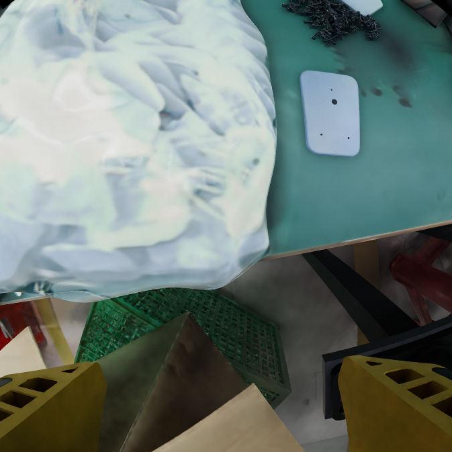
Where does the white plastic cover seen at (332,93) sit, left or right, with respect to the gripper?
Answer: right
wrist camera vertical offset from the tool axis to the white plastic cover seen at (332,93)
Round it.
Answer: up 13 centimetres
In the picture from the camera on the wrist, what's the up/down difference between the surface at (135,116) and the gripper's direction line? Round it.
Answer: up 10 centimetres
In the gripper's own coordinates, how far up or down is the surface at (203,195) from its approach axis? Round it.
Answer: up 5 centimetres
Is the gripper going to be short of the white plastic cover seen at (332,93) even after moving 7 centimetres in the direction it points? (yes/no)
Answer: yes
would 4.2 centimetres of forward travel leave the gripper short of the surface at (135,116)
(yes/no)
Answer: yes
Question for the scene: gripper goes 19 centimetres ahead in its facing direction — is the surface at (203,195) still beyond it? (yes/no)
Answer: no
